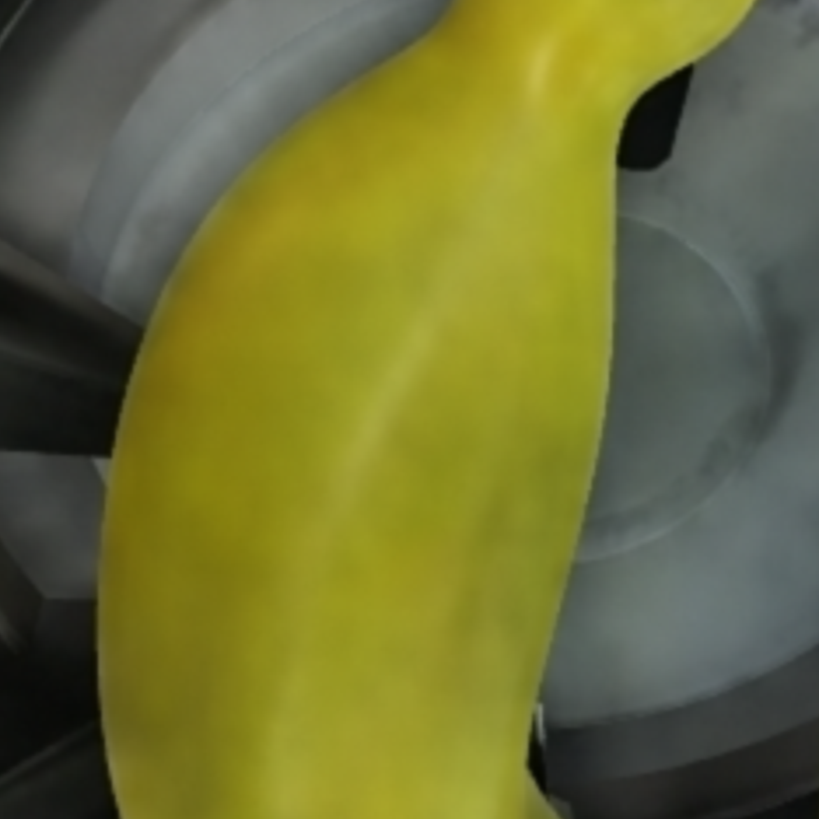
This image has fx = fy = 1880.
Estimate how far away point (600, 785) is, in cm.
17.9
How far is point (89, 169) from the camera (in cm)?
14.6
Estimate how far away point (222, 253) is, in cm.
10.8
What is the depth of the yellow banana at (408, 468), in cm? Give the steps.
Actual size ≈ 2.8 cm
Edge pixels: (115, 435), (591, 489)
Size in pixels = sqrt((591 - 115)^2 + (489 - 435)^2) = 479 px
Distance = focal length * actual size / size in pixels = 1880 * 2.8 / 479 = 11.0 cm
